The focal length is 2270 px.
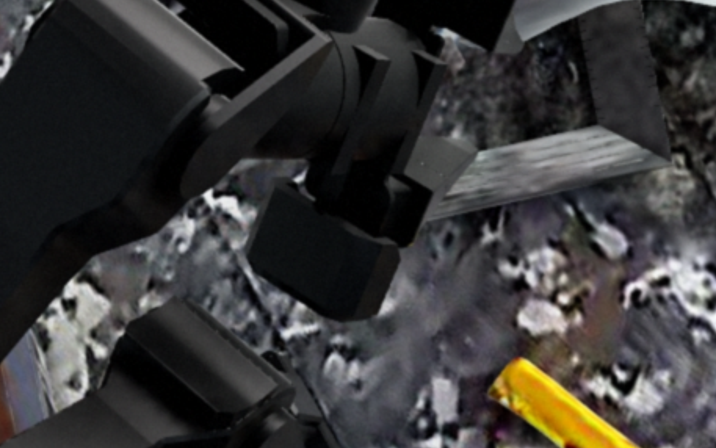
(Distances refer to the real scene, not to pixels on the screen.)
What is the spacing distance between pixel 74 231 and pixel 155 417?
0.233 meters

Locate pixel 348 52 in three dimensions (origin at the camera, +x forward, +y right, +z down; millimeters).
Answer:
(849, -4, -64)

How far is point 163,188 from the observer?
765mm

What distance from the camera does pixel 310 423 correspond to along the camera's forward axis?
1099 mm

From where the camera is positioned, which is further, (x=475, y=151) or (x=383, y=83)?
(x=475, y=151)

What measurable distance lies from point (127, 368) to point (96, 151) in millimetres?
255

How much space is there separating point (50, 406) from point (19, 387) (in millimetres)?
19

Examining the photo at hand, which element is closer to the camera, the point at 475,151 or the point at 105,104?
the point at 105,104

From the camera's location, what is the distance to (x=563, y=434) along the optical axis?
1.072 metres

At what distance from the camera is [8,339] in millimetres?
774

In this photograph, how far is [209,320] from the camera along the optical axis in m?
1.023

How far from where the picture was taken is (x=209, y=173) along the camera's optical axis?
30.22 inches

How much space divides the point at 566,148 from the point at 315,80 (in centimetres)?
30.1

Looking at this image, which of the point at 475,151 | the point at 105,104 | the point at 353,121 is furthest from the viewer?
the point at 475,151

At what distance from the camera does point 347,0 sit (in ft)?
2.617

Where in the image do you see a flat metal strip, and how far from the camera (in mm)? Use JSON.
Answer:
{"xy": [624, 127], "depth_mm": 1102}

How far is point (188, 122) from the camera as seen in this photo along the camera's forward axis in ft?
2.449

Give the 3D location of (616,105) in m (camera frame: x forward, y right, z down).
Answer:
(1.105, 0.126, -0.058)
